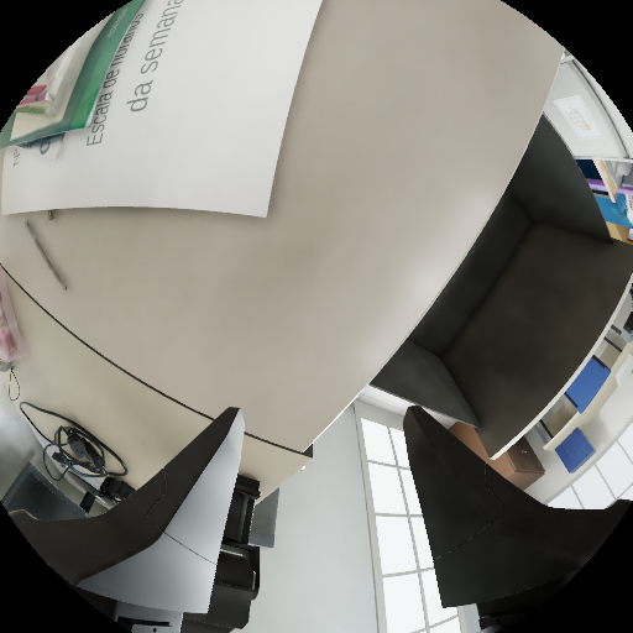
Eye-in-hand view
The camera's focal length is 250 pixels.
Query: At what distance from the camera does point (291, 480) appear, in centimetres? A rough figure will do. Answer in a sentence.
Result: In this image, the depth of point (291, 480) is roughly 111 cm.
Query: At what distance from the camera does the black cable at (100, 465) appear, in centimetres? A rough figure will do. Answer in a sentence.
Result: Along the camera's viewing axis, the black cable at (100, 465) is 21 cm out.
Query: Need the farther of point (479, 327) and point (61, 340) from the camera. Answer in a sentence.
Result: Out of point (479, 327) and point (61, 340), the one further from the camera is point (479, 327).
